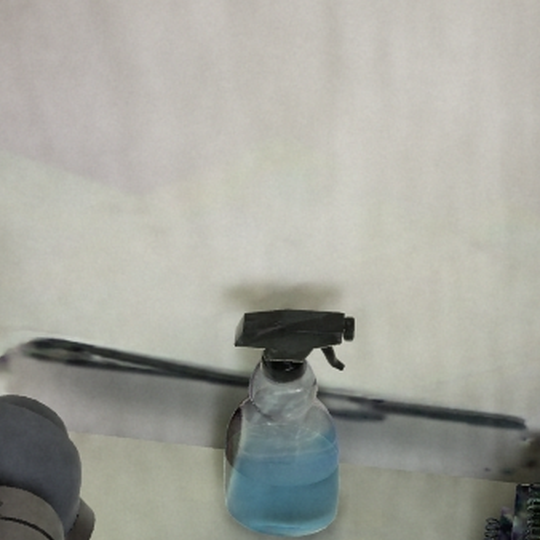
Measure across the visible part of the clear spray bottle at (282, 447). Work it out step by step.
True size: about 9.0 cm
Endpoints: (225, 447), (338, 447)
Size in the image = 338 - 225 = 113 px
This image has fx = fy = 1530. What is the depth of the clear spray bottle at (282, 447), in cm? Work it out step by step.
Distance = focal length * true size / size in the image = 1530 * 9.0 / 113 = 121.9 cm
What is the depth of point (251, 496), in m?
1.237
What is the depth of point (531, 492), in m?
1.260
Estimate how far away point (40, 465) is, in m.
0.850
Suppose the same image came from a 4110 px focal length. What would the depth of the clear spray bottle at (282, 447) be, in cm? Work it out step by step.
Distance = focal length * true size / size in the image = 4110 * 9.0 / 113 = 327.3 cm
